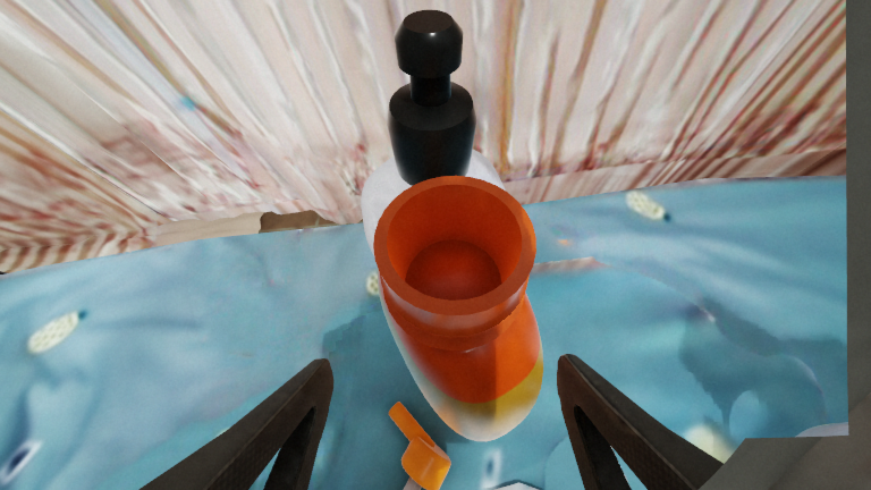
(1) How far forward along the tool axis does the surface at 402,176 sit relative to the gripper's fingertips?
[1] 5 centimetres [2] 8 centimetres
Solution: 1
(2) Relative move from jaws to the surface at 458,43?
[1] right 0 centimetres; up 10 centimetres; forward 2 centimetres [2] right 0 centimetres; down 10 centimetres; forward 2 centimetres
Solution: 1
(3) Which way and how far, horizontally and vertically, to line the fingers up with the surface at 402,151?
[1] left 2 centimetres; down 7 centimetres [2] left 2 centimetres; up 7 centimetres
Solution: 2
